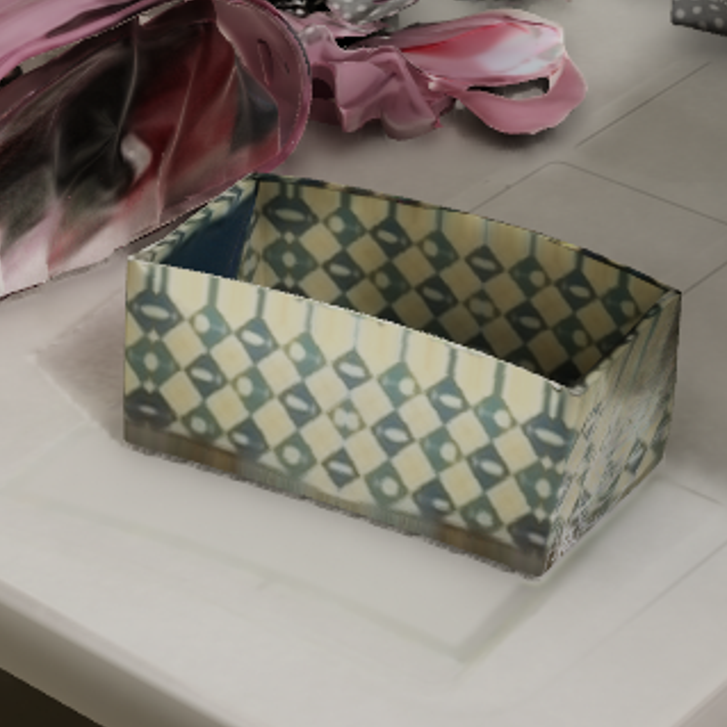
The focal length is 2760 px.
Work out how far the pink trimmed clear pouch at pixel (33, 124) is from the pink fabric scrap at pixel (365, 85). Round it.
16 cm

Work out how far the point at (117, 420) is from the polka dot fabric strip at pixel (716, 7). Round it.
34 cm

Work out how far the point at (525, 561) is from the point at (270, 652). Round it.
8 cm

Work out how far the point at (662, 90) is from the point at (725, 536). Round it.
29 cm

